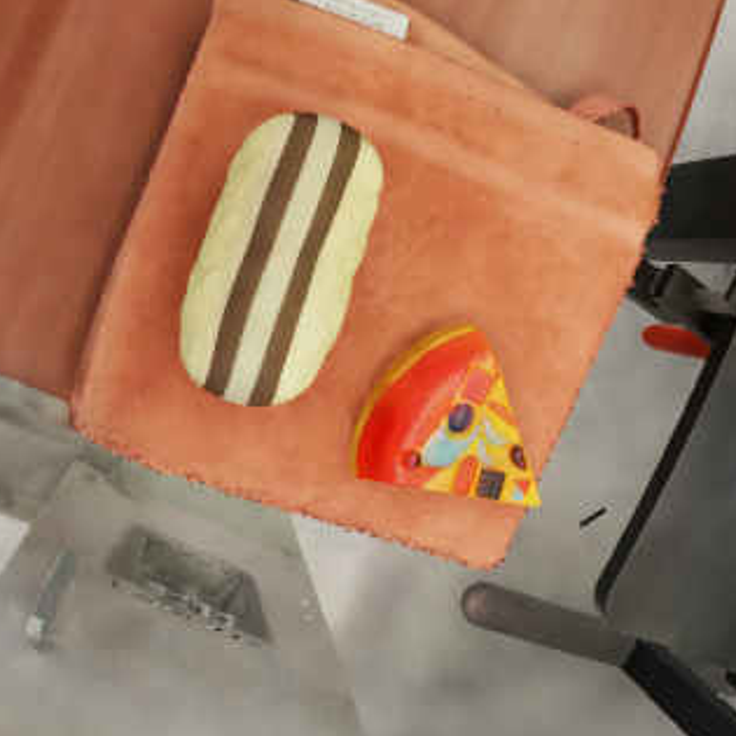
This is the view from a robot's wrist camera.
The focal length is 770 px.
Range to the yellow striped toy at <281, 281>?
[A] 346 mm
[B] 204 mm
[B]
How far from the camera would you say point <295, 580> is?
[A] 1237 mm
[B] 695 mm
[B]
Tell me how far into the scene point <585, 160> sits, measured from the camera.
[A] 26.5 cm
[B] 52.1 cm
[A]
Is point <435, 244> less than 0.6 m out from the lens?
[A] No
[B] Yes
[B]
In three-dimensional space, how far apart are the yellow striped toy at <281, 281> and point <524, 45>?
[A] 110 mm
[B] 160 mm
[B]
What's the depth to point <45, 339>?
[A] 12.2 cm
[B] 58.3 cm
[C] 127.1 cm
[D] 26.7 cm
[D]
